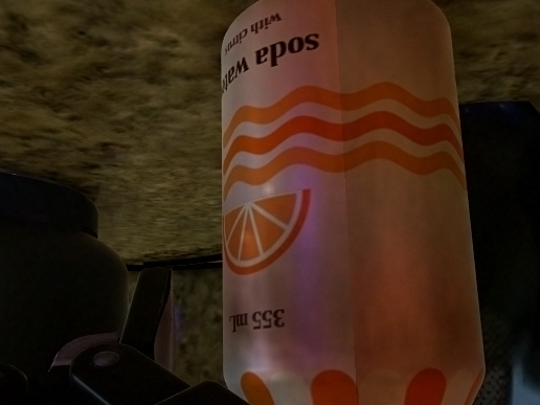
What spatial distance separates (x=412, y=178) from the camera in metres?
0.16

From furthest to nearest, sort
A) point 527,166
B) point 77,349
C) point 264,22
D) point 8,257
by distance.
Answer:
1. point 8,257
2. point 527,166
3. point 264,22
4. point 77,349

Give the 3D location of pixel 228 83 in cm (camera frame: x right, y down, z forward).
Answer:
(-1.1, -3.2, 18.2)

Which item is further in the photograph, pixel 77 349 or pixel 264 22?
pixel 264 22

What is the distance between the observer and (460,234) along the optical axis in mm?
163

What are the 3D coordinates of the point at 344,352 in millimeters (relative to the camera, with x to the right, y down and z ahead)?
(16, 32, 145)

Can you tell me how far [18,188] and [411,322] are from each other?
0.24 meters

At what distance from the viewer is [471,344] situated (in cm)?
15.6

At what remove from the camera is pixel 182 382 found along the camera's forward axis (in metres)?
0.10

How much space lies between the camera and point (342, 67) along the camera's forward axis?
0.530ft

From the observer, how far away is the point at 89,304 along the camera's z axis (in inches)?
13.54

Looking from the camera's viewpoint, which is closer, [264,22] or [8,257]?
[264,22]

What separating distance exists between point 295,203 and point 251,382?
0.04m

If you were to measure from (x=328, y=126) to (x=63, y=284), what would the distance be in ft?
0.71

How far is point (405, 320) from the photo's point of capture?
0.15 m

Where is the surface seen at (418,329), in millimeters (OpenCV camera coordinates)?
(32, 28, 147)

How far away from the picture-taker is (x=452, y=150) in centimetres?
16.9

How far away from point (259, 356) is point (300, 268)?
0.02 m

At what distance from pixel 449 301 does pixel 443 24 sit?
0.07 metres

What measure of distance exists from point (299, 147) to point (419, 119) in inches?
1.17

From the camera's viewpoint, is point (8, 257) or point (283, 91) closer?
point (283, 91)

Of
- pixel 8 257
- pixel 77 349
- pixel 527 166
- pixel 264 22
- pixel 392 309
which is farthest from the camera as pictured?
pixel 8 257

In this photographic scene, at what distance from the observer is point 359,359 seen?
0.14 metres
